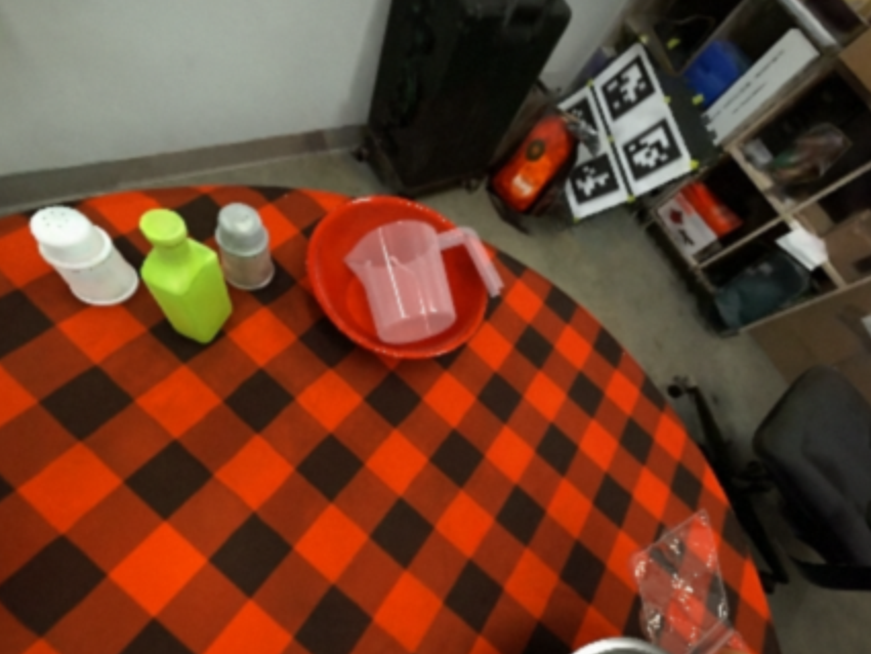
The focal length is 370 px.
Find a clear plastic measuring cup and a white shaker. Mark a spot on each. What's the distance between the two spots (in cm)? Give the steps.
Clear plastic measuring cup: at (410, 292), depth ≈ 30.1 cm
White shaker: at (60, 238), depth ≈ 23.3 cm
Gap in the image plane ≈ 21.5 cm
Depth gap = 30.1 - 23.3 = 6.8 cm
Distance = sqrt(gap in the image plane^2 + depth gap^2) = sqrt(21.5^2 + 6.8^2) = 22.5 cm
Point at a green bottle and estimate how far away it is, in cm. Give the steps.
Pixel: (183, 271)
Edge pixels: (152, 293), (214, 252)
Span in pixels = sqrt((214 - 152)^2 + (293 - 252)^2) = 74 px
Actual span ≈ 4.8 cm
Depth = focal length * actual span / span in pixels = 370 * 4.8 / 74 = 24.0 cm
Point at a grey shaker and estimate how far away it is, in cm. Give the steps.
Pixel: (249, 263)
Edge pixels: (236, 203), (251, 288)
Span in pixels = sqrt((251 - 236)^2 + (288 - 203)^2) = 86 px
Actual span ≈ 7.4 cm
Depth = focal length * actual span / span in pixels = 370 * 7.4 / 86 = 31.8 cm
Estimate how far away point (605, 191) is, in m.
1.619
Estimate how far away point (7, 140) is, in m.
0.839
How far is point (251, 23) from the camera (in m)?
0.897
